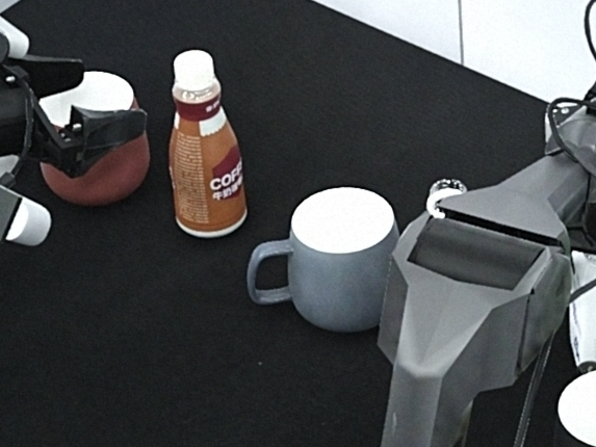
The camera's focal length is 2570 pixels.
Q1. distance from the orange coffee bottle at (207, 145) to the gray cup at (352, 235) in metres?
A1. 0.14m

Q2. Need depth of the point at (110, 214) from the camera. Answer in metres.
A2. 2.16m

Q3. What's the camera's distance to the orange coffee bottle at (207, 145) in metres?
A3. 2.06m

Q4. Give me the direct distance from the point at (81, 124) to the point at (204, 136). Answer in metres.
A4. 0.16m

